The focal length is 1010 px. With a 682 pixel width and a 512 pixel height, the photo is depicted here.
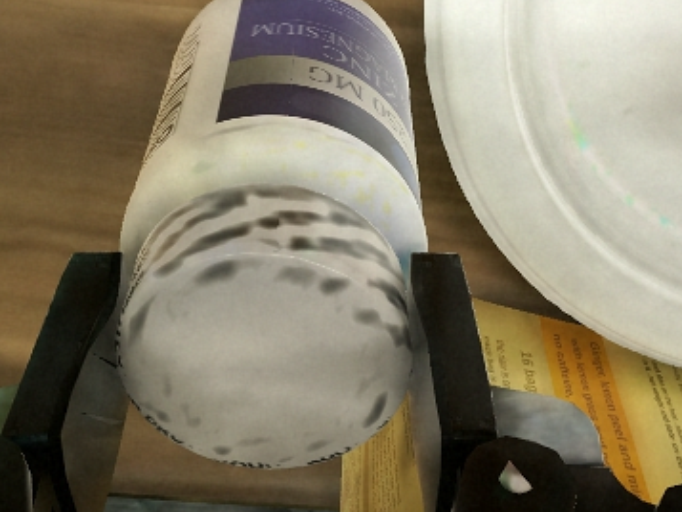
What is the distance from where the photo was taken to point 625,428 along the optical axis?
0.250 metres

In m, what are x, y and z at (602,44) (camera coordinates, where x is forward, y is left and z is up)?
(0.233, -0.060, 0.049)

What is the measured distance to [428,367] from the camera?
122mm

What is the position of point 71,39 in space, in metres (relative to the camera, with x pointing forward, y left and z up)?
(0.233, 0.063, 0.051)

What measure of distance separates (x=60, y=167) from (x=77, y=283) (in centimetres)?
12.9

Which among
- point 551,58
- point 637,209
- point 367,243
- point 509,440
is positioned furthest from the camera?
point 637,209

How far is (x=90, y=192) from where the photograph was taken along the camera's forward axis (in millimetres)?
258

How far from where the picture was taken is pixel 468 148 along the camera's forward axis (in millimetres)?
225

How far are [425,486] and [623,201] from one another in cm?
15.1

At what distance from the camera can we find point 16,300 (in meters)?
0.279

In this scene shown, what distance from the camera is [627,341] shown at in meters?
0.261

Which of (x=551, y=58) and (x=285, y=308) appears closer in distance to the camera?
(x=285, y=308)

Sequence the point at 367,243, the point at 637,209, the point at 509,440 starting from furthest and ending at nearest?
the point at 637,209 > the point at 367,243 > the point at 509,440

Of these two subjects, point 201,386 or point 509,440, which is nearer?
point 509,440

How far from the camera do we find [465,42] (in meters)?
0.210

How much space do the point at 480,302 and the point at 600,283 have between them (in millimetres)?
37

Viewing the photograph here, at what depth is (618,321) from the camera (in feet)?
0.839

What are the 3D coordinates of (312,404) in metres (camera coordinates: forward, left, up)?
(0.135, 0.004, -0.020)

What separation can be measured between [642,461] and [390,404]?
130 mm

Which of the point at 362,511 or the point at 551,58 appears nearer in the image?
the point at 551,58

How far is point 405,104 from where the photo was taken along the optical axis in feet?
0.569

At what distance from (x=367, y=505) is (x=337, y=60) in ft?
0.455

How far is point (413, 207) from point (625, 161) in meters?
0.125
